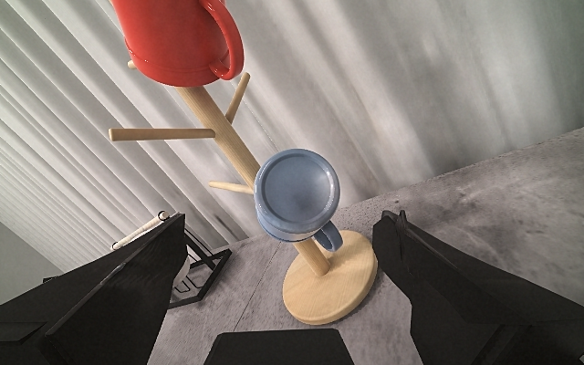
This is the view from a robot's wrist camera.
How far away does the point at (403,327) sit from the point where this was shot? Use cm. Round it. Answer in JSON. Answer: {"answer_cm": 19}
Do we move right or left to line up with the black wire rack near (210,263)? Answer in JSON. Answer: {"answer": "left"}
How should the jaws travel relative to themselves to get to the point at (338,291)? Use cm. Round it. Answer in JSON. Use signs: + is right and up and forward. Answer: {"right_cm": 6, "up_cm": -14, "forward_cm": 7}
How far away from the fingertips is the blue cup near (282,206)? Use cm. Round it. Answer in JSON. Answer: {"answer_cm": 4}
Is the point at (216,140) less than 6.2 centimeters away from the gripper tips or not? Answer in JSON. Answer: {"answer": false}
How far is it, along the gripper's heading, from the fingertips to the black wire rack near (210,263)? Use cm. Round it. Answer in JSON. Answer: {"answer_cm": 28}
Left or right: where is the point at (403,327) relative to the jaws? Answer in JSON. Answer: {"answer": "right"}
